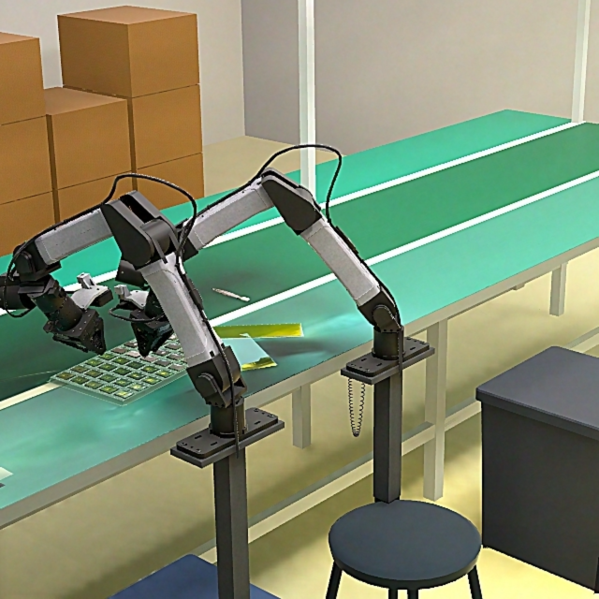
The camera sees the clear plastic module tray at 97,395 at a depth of 249 centimetres.
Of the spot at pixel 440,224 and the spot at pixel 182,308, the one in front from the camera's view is the spot at pixel 182,308.
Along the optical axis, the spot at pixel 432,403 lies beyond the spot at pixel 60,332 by 111 centimetres.
